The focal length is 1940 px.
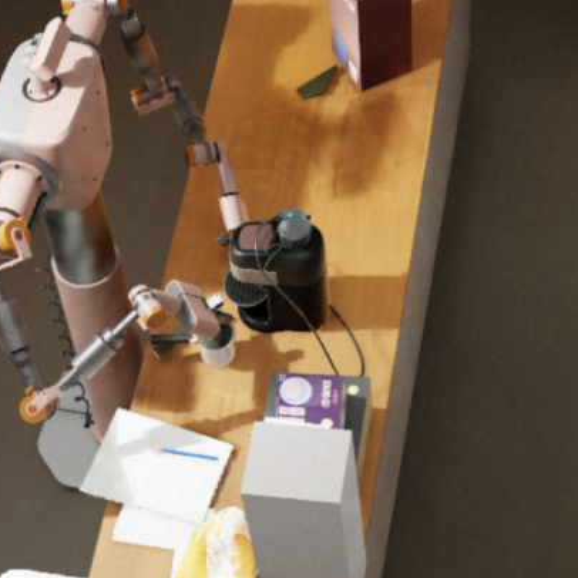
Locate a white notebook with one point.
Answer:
[135,457]

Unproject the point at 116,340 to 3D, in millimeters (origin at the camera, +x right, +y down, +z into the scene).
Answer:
(-389, 117, 4358)

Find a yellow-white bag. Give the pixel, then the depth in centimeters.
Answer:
(221,571), 424.2 centimeters

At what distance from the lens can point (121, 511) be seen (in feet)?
14.610

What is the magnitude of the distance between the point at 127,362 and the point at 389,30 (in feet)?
3.733

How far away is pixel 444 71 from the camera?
18.404 ft

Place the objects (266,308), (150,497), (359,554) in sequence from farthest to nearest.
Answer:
1. (266,308)
2. (150,497)
3. (359,554)

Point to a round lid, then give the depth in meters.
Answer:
[298,235], 4.474 meters

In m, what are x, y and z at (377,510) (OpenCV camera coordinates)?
(0.231, 0.576, 5.034)

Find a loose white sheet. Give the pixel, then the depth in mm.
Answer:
(141,521), 4432 mm

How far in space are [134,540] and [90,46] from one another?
3.772 ft

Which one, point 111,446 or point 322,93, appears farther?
point 322,93

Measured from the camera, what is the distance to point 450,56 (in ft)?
18.826

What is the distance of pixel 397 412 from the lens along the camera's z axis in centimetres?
528.6

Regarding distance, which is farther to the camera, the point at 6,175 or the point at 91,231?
the point at 91,231

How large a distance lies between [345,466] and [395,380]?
130.6 cm

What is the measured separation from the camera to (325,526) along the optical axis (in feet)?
12.688

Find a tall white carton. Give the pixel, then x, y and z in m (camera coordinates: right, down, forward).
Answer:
(306, 563), at (0.037, 0.568, 4.013)

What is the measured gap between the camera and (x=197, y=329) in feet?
14.595

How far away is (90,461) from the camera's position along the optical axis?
18.232 ft

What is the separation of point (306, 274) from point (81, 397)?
1245 mm

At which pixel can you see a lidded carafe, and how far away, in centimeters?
[225, 355], 463.4 centimeters

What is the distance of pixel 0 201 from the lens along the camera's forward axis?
433.5cm
